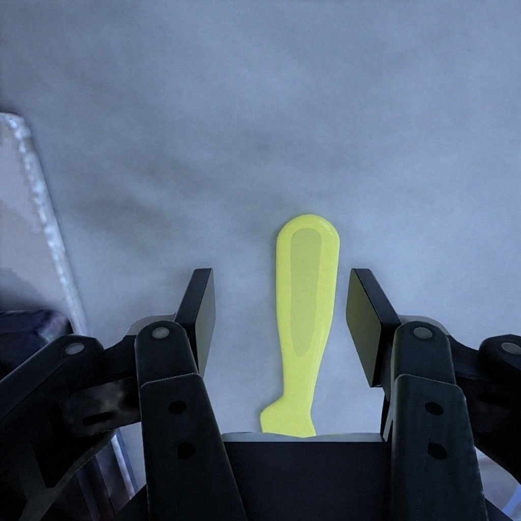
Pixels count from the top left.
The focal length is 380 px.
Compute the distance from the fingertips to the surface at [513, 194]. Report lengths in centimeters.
8.7 cm
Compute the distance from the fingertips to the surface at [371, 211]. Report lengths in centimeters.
4.3 cm
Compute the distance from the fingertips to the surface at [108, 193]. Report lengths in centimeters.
7.1 cm
